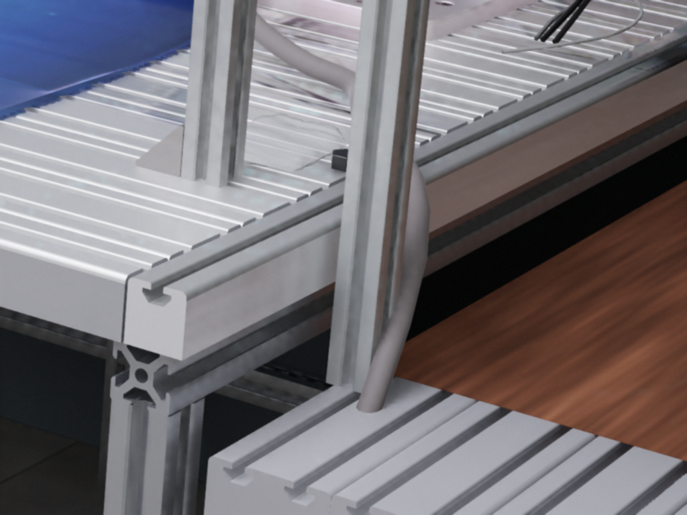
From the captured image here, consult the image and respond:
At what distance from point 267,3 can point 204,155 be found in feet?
1.490

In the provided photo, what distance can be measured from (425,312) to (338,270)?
126.6 centimetres

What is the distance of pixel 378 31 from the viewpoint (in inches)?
61.83

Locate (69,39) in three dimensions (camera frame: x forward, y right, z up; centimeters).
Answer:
(194.6, -19.8, 15.8)

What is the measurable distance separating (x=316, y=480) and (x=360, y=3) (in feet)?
2.071

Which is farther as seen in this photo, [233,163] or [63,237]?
[233,163]

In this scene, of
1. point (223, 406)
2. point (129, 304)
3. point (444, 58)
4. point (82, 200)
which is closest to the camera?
point (129, 304)

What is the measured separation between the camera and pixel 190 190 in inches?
64.88

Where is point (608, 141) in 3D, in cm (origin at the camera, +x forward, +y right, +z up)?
(200.8, 19.7, 8.6)

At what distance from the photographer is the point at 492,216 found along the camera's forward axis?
6.144 feet

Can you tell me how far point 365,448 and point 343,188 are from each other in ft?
0.610

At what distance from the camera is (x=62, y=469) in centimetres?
306.2

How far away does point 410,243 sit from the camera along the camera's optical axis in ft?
5.432

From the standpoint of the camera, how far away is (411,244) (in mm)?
1655

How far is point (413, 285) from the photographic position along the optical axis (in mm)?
1641

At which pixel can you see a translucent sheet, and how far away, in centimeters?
(288, 152), 170.7 centimeters

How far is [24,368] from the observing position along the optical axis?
3.149m

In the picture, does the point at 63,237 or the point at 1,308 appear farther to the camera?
the point at 1,308
